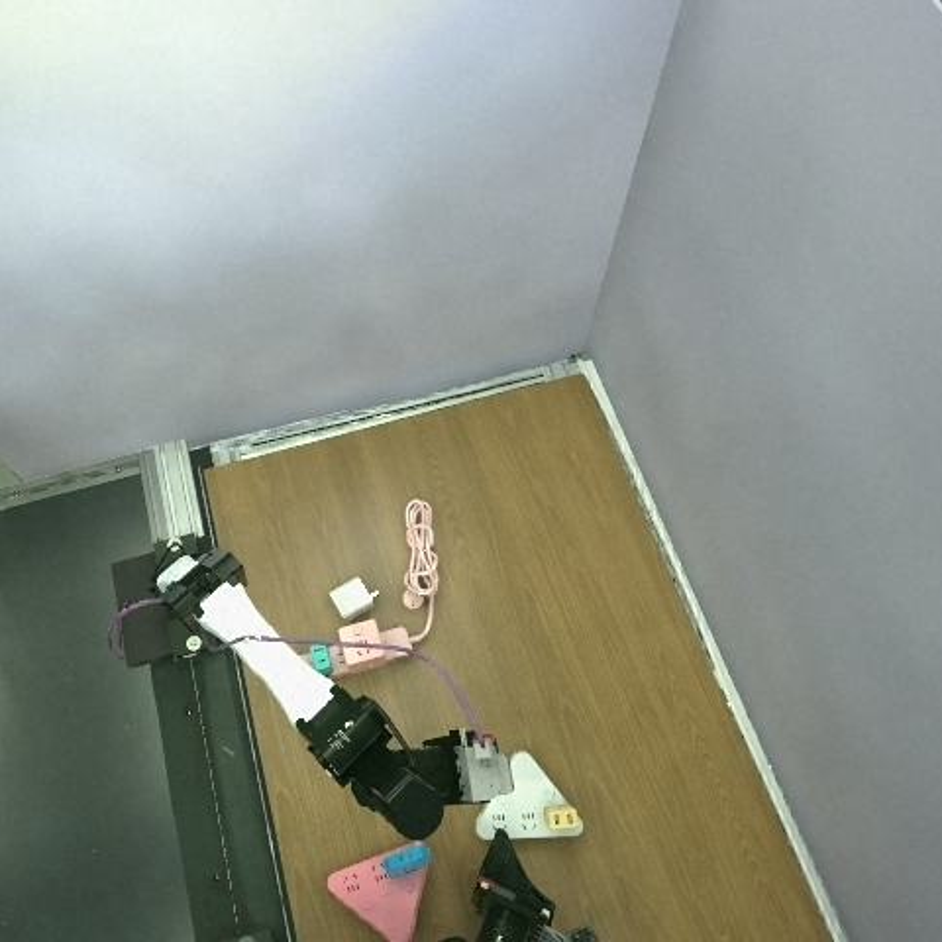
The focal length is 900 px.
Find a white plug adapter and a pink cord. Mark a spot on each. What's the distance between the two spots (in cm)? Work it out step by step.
White plug adapter: pixel (352, 591), depth: about 144.7 cm
Pink cord: pixel (417, 597), depth: about 144.6 cm
Offset in the image plane: about 10.5 cm
Depth offset = 144.7 - 144.6 = 0.1 cm
Distance = sqrt(offset in the image plane^2 + depth offset^2) = sqrt(10.5^2 + 0.1^2) = 10.5 cm
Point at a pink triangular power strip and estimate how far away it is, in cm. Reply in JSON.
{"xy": [395, 901], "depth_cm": 123.4}
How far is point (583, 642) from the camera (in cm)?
140.8
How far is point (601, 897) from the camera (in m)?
1.25
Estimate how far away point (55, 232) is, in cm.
112.0
